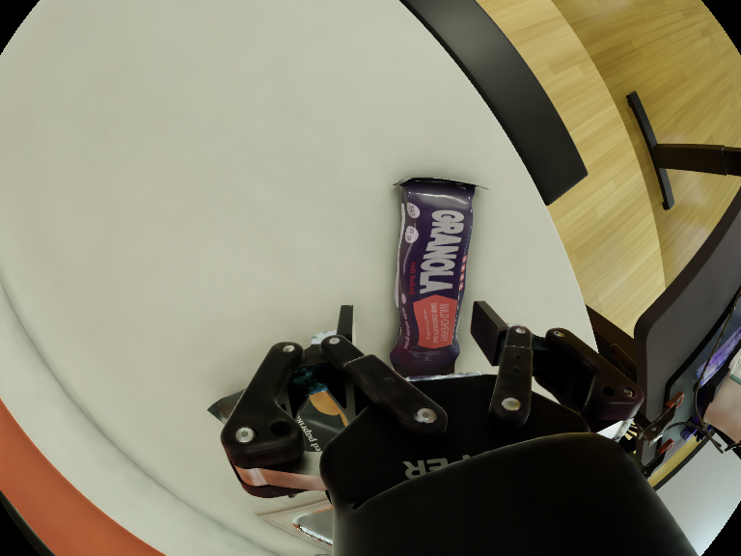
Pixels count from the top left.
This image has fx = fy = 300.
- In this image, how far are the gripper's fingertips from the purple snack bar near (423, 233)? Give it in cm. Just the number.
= 4.8
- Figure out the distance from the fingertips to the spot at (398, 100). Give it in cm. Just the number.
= 13.2
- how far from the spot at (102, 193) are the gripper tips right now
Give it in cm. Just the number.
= 27.1
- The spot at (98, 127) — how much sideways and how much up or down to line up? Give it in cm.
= 25.7 to the left / 14.8 up
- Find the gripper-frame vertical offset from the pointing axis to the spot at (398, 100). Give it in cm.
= 12.8 up
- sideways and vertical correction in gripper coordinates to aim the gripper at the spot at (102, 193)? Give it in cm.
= 25.3 to the left / 8.8 up
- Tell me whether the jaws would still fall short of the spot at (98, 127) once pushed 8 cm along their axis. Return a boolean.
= False
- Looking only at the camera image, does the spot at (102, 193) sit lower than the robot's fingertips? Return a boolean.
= False
